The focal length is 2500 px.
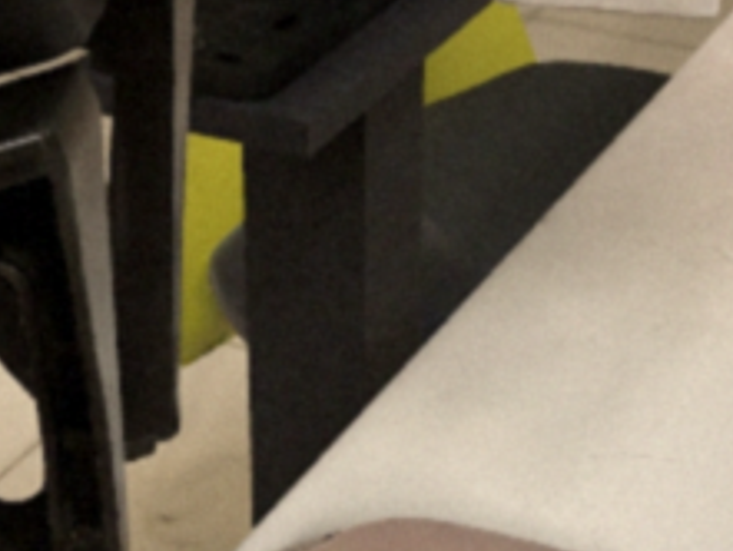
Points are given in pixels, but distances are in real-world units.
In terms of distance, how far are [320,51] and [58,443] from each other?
0.566 m

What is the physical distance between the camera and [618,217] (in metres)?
0.774

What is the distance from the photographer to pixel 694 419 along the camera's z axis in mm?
668

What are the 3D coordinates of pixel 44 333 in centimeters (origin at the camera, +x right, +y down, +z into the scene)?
(-3.6, 0.6, 27.9)

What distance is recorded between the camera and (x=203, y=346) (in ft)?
4.962

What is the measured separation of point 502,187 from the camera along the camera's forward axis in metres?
1.491

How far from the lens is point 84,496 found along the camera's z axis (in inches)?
11.86

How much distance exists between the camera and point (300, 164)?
0.920 metres

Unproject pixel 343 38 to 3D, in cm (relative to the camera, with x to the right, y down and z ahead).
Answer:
(-0.8, -8.1, 86.3)

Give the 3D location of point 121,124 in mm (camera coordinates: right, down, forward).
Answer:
(-32, -20, 327)

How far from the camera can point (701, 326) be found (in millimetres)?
713

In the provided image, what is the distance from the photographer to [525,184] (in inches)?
58.89

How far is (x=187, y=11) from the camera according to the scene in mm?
330
